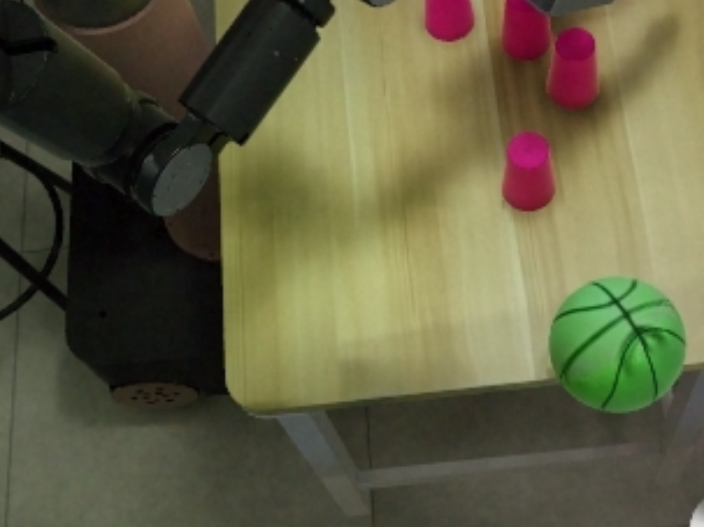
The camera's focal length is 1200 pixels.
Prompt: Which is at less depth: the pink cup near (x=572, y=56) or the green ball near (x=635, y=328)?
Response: The green ball is closer.

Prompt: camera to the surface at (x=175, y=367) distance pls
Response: About 1.86 m from the camera.

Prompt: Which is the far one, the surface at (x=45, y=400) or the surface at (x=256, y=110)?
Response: The more distant is the surface at (x=45, y=400).

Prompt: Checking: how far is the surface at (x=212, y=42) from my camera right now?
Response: It's roughly 2.33 m from the lens.

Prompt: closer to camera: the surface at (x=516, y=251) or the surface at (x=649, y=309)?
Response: Closer: the surface at (x=649, y=309)

